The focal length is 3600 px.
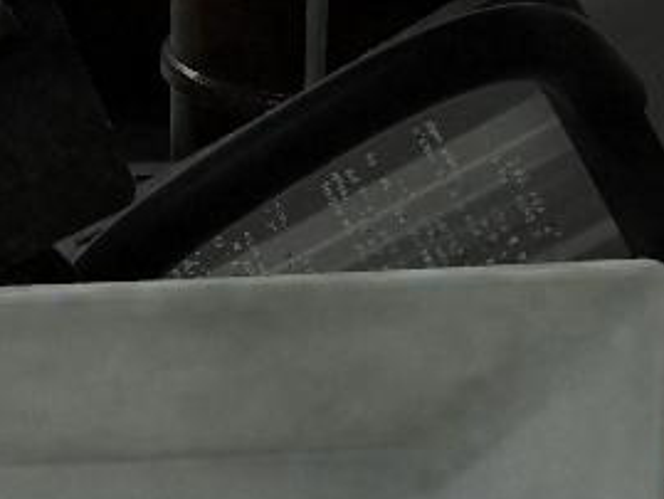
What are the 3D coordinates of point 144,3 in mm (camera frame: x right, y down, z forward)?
(-69, -90, 1317)

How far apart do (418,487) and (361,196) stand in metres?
0.179

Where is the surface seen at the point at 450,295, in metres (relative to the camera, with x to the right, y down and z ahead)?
(0.017, 0.007, 0.523)

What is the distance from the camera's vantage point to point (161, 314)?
518 millimetres

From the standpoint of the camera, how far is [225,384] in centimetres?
52.9

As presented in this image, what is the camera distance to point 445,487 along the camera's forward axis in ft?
1.791

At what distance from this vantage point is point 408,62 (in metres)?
0.659

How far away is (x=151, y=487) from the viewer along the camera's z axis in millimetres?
539

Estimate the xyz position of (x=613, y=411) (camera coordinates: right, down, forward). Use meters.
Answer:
(0.042, 0.024, 0.535)

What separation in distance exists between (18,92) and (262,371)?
0.131m

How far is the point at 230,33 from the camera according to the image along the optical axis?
102.0cm

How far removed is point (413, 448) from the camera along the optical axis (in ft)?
1.784

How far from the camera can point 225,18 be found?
1.019m

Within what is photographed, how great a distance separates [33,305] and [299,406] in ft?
0.151

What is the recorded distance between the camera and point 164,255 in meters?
0.663
